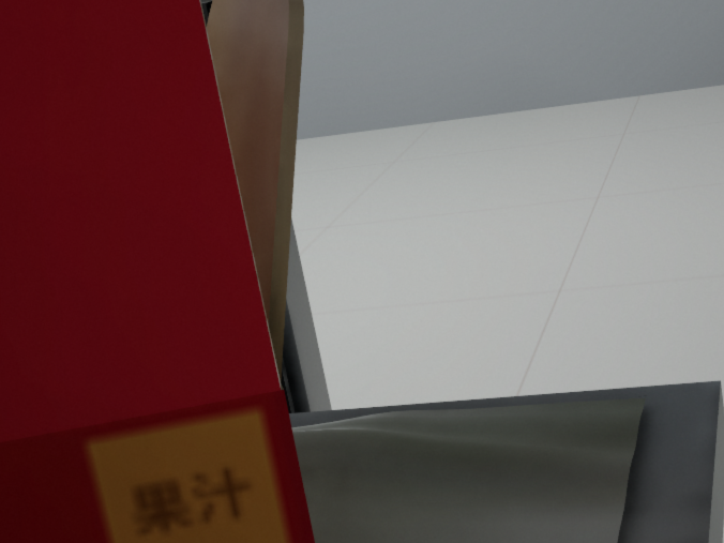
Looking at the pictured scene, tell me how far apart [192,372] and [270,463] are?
19 mm

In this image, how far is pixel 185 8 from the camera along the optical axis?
0.206 metres

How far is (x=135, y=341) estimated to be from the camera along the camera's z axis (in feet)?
0.689

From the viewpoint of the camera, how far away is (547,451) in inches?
17.88

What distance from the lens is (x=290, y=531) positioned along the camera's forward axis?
0.218 meters

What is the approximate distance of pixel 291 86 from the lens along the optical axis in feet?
0.724

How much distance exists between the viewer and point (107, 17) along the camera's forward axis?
0.205 meters

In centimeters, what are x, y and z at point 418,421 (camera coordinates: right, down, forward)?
(2.1, 5.5, 50.1)

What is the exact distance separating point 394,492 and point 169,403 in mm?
245

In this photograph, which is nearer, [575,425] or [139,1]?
[139,1]

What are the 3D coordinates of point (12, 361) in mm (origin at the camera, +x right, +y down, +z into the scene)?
(-52, 14, 209)

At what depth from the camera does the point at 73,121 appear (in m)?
0.207

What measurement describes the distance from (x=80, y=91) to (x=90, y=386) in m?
0.044

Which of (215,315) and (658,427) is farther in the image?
(658,427)

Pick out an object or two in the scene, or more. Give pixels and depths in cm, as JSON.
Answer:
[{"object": "grey flat sheet", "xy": [390, 482], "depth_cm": 45.0}]

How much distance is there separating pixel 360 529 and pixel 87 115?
25.2cm

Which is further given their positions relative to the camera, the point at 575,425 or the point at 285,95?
the point at 575,425

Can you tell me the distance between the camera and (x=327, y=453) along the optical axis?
464mm
